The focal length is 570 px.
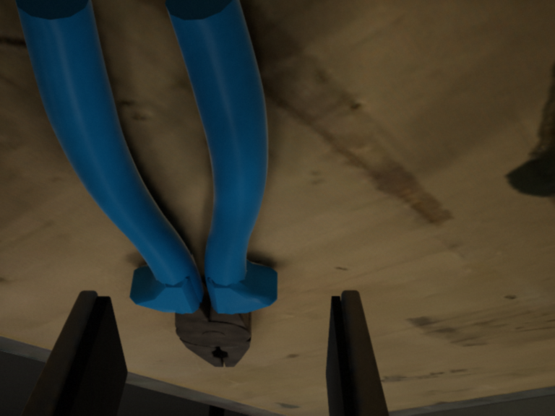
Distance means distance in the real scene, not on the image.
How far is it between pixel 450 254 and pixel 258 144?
0.333 ft

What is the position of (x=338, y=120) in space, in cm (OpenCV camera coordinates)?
(1.5, -2.1, 14.0)

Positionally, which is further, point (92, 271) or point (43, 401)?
point (92, 271)

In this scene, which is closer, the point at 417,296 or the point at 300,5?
the point at 300,5

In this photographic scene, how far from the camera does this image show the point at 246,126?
0.12m

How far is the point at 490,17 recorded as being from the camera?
113 mm

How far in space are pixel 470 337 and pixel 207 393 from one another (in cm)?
17.8

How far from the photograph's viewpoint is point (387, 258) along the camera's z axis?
8.00 inches

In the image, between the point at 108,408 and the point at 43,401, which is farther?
the point at 108,408

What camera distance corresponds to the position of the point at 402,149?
0.491 ft

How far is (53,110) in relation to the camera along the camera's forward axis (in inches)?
4.60

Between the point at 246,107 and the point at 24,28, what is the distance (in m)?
0.04

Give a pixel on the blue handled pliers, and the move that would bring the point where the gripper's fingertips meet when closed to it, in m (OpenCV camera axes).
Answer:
(236, 113), offset (0.005, -0.051, -0.026)

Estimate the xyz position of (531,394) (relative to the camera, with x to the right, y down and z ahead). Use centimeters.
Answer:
(16.2, 11.9, 36.5)

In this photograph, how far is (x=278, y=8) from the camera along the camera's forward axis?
11.2 centimetres

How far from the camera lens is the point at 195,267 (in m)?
0.19

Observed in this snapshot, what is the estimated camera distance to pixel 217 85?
0.11 meters

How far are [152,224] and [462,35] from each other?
0.09 m
